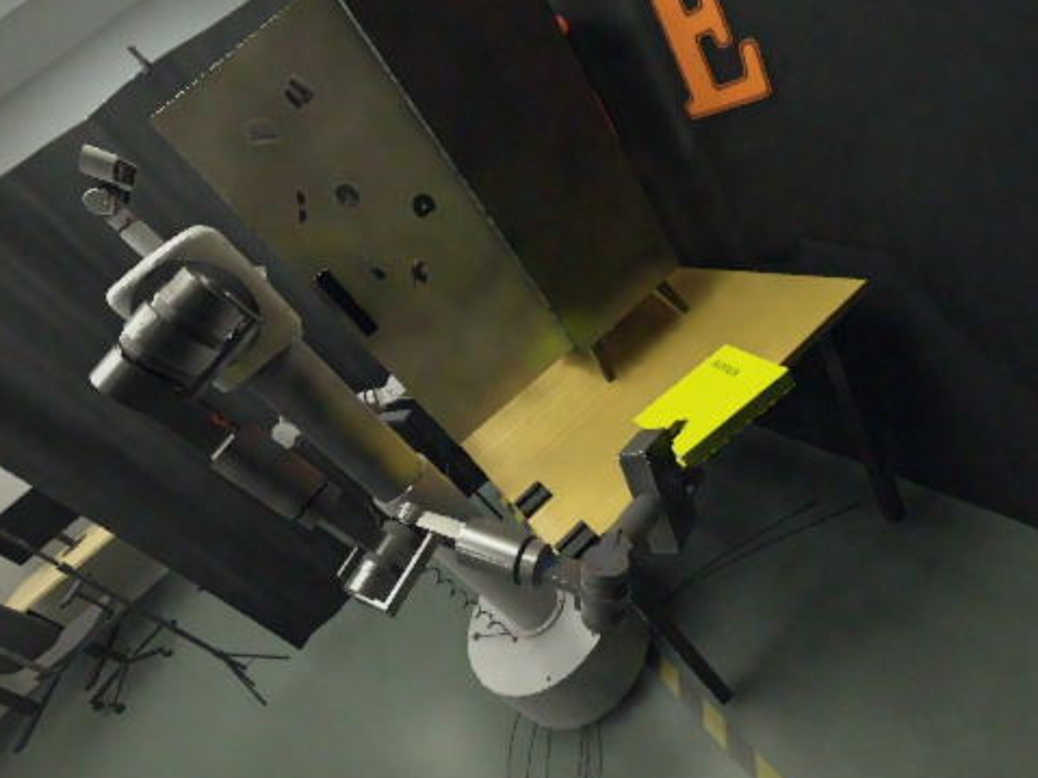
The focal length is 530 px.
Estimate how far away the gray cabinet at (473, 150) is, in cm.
99.7
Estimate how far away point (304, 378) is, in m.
1.057
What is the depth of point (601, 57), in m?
1.200
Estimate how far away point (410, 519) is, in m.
0.774
